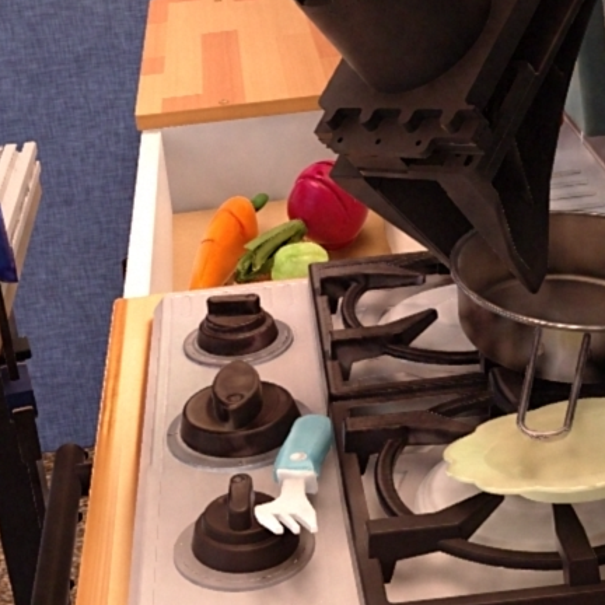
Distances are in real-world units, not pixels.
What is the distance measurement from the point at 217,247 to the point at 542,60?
41.8cm

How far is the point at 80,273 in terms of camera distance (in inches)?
59.36

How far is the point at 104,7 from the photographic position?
4.582 ft

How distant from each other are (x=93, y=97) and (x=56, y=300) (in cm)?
22.7

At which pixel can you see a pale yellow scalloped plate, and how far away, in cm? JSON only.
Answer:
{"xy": [587, 467], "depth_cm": 47.0}

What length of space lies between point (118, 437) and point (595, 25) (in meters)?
0.306

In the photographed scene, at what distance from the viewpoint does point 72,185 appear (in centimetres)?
146.8

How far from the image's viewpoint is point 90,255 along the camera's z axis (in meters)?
1.500

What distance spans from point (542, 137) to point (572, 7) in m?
0.051

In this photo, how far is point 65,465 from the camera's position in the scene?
63.8 cm

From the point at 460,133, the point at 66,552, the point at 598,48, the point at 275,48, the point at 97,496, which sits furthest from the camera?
the point at 275,48

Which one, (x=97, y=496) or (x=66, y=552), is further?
(x=66, y=552)

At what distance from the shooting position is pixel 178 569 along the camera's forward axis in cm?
47.0

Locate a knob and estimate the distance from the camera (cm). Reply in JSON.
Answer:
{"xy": [216, 420], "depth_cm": 53.7}

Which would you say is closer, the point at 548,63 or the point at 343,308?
the point at 548,63

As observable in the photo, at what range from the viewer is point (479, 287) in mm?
583

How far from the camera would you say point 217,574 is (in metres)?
0.463

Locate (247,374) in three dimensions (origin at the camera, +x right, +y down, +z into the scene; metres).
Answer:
(-0.021, 0.028, 0.548)

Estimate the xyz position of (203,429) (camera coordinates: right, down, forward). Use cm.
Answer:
(-3.7, 4.7, 53.3)
